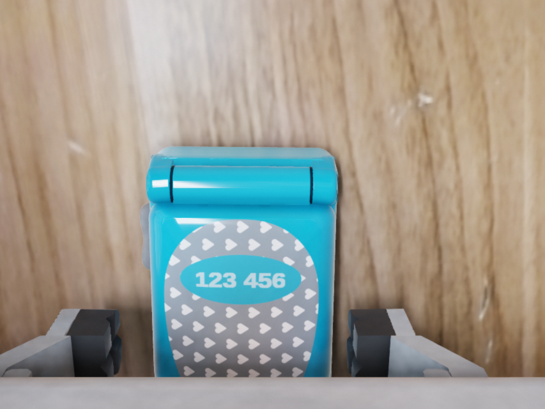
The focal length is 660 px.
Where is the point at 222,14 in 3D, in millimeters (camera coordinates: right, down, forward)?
(-14, -52, 181)

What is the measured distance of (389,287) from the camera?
204 mm

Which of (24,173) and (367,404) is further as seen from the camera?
(24,173)

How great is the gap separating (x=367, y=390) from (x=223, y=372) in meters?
0.064

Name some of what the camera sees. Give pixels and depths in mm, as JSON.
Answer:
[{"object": "blue rounded box", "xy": [241, 234], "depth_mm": 169}]

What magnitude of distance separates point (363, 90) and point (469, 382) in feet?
0.292

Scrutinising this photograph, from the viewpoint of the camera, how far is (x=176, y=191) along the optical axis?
0.169 meters

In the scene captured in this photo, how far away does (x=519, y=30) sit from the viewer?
7.17 inches

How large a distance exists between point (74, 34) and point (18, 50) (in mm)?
17

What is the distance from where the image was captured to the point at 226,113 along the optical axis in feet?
0.618

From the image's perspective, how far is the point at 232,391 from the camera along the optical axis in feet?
0.406

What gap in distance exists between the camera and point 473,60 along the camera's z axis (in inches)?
7.25

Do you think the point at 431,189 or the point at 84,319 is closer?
the point at 84,319

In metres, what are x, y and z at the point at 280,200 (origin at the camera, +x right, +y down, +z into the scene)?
(0.002, -0.001, 0.171)

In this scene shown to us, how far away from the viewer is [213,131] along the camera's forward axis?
0.622 feet

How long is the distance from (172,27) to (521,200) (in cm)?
11.2

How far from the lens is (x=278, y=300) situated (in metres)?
0.173

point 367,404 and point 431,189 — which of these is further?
point 431,189
